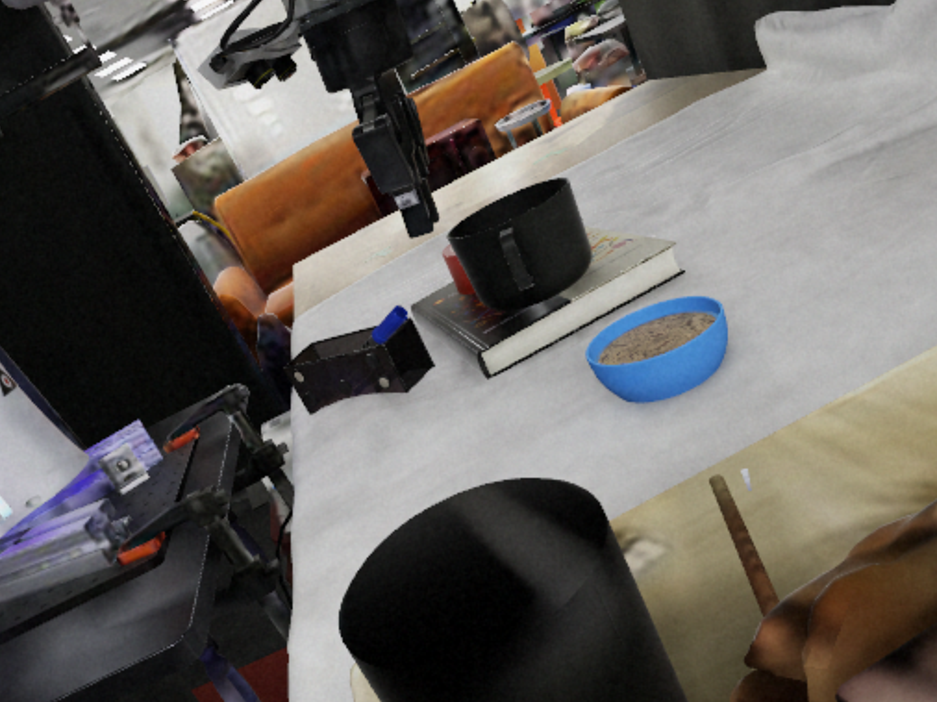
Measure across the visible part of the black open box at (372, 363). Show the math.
True span ≈ 15.6 cm
Edges: (292, 384), (427, 349)
Span in the image = √((427 − 292)² + (384 − 349)²) = 139 px
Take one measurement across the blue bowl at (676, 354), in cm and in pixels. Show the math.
True span ≈ 9.3 cm
Edges: (596, 377), (727, 324)
Span in the image = √((727 − 596)² + (377 − 324)²) = 141 px
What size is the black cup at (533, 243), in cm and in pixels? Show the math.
True span ≈ 11.9 cm
Edges: (466, 277), (581, 220)
Span in the image = √((581 − 466)² + (277 − 220)²) = 128 px
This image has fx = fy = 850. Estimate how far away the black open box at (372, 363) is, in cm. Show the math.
Distance = focal length × true span / span in the image = 850 × 15.6 / 139 = 95.4 cm
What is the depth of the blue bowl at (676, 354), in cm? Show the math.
Distance = focal length × true span / span in the image = 850 × 9.3 / 141 = 56.1 cm
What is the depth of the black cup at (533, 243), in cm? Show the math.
Distance = focal length × true span / span in the image = 850 × 11.9 / 128 = 79.0 cm
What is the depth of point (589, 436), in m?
0.595
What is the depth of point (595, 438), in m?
0.589
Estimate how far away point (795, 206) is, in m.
0.809
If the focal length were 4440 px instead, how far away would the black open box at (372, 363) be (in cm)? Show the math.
Distance = focal length × true span / span in the image = 4440 × 15.6 / 139 = 498.3 cm
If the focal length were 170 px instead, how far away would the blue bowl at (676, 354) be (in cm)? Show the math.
Distance = focal length × true span / span in the image = 170 × 9.3 / 141 = 11.2 cm
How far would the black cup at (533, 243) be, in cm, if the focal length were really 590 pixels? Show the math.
Distance = focal length × true span / span in the image = 590 × 11.9 / 128 = 54.9 cm
